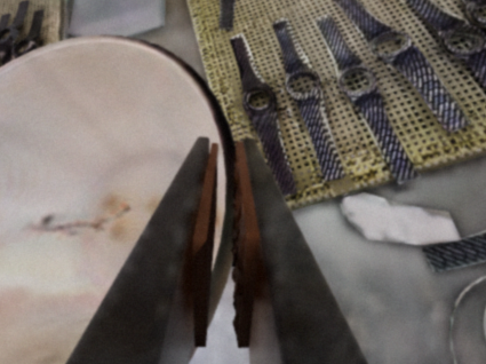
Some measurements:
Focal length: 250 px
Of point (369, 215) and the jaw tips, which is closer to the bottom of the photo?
Point (369, 215).
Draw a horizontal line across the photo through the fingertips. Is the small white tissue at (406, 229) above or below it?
Below.
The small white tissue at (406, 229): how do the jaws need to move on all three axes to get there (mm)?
150 millimeters to the right / 97 millimeters down / 94 millimeters forward.
